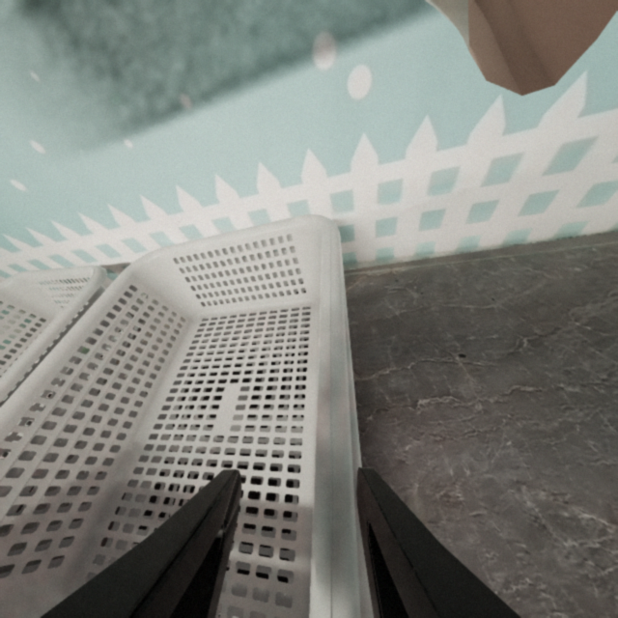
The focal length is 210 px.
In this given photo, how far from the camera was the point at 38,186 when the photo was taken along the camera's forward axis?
0.290m

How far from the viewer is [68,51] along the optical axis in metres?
0.187

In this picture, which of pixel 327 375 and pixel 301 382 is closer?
pixel 327 375

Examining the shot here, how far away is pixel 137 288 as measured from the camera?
0.857 feet

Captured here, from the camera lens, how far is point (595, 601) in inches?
5.08

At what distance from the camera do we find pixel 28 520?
0.157m

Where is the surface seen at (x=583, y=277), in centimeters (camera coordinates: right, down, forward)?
(31.0, -3.5, 23.7)

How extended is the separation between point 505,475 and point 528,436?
0.039 metres

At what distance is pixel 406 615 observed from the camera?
0.050 meters

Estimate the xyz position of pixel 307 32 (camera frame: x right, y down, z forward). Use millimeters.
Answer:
(-1, -224, 170)

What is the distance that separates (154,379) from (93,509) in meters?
0.116

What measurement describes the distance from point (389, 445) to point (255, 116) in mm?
350

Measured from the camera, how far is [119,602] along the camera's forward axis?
0.108 feet

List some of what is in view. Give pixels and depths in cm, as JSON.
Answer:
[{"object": "white plastic basket", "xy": [320, 538], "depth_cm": 7.7}]

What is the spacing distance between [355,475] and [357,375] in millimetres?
135

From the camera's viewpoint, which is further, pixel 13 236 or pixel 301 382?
pixel 13 236

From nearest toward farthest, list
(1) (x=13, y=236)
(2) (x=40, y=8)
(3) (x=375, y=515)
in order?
(3) (x=375, y=515)
(2) (x=40, y=8)
(1) (x=13, y=236)

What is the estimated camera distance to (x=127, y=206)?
0.307 meters
